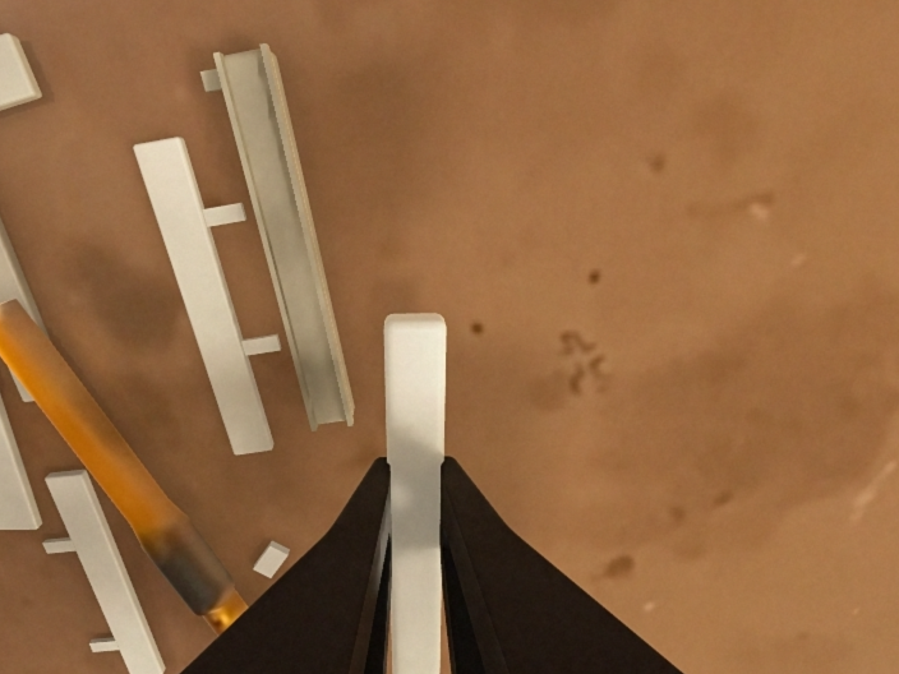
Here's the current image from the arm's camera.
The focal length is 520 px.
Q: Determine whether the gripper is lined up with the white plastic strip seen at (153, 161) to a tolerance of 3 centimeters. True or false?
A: False
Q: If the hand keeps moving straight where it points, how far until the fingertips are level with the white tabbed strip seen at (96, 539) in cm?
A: 2.8
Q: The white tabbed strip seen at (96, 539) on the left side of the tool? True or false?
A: True
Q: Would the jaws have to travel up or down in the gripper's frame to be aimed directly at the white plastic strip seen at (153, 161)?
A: up
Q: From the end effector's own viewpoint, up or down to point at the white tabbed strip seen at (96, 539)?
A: down
